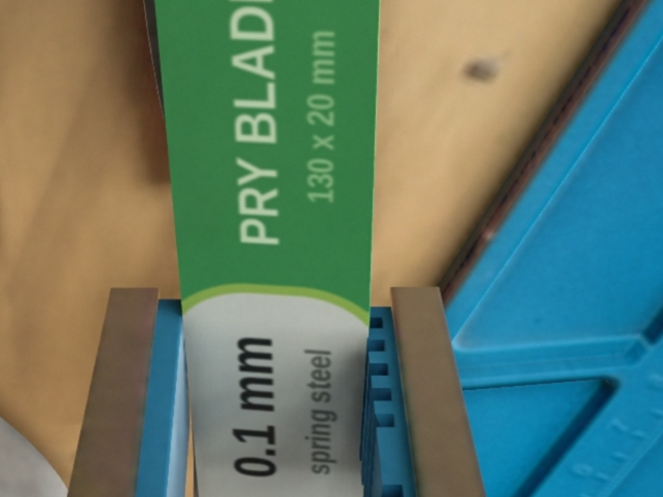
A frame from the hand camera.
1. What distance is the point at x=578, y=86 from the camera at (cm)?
around 15.3 centimetres
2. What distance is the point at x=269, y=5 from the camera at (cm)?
around 11.6 centimetres
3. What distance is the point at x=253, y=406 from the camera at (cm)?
around 15.0 centimetres
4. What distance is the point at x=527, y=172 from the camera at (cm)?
around 16.0 centimetres
